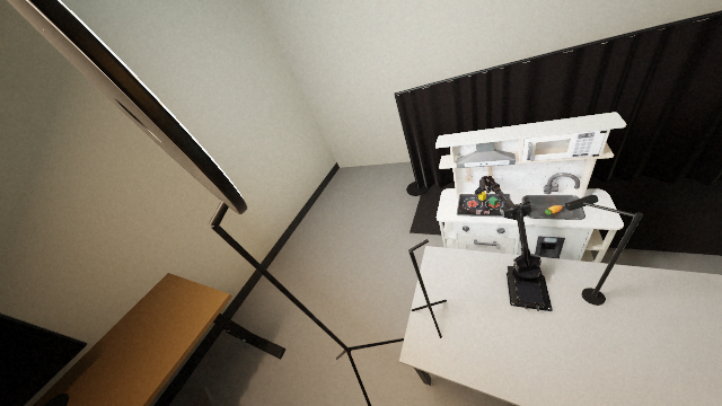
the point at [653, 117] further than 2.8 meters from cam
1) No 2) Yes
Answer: 1
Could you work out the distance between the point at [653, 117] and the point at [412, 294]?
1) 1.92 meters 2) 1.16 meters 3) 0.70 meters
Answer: 1
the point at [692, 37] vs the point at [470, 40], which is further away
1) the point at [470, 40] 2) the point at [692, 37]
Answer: 1
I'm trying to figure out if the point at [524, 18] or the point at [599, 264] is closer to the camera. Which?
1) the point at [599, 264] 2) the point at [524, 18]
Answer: 1
